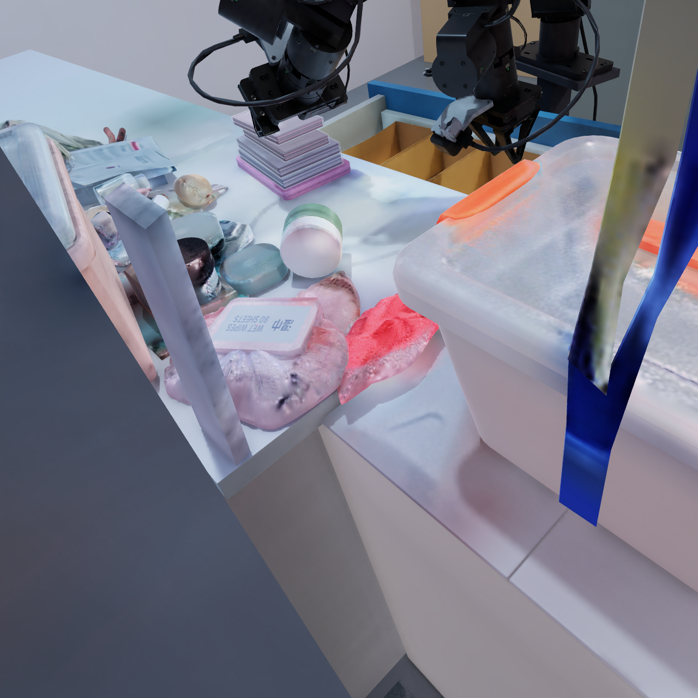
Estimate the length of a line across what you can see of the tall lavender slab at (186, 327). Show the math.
Real span ~ 21.5 cm
Endpoints: (126, 183), (242, 459)
Span in the image = sqrt((242 - 126)**2 + (459 - 183)**2) = 299 px
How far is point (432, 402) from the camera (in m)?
0.46
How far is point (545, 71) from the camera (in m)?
0.90
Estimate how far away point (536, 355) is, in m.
0.26
